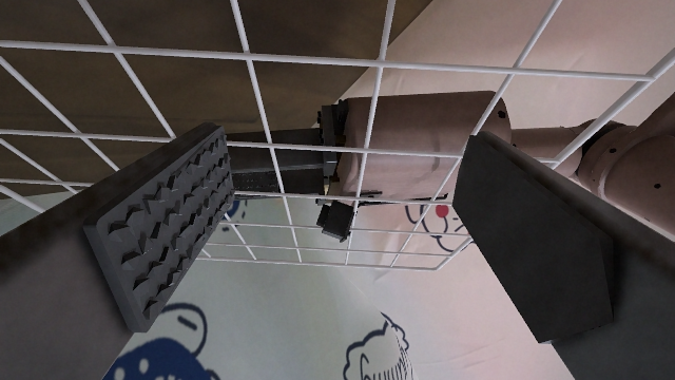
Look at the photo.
The distance of the white wire grid panel seen at (616,109) from pixel (275,139) is about 16.9 centimetres.
Along the camera's viewing axis, the white wire grid panel seen at (616,109) is 11.8 centimetres out.
The vector from pixel (476,176) to pixel (639,81) has a length of 9.0 centimetres.
